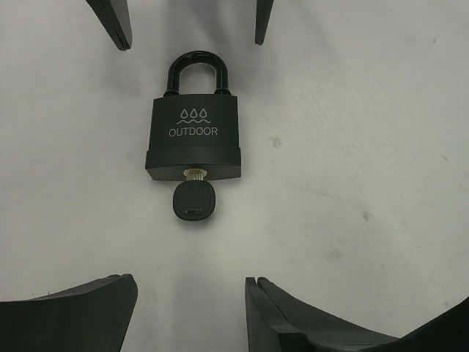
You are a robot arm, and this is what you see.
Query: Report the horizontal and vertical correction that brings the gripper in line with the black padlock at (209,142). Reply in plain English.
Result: Depth aside, aligning with the black padlock at (209,142) needs a move of 3 millimetres right and 14 millimetres up.
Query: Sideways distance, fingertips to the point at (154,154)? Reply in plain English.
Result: With respect to the gripper tips, the lateral displacement of the point at (154,154) is 29 millimetres left.
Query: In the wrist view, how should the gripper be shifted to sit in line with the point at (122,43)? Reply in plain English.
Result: In the plane at right angles to the fingers, the tool must move to align with the point at (122,43) by 48 millimetres left and 63 millimetres up.
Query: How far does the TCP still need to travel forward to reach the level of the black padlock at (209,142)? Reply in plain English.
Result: The remaining forward travel before the fingers are even with the black padlock at (209,142) is 81 millimetres.
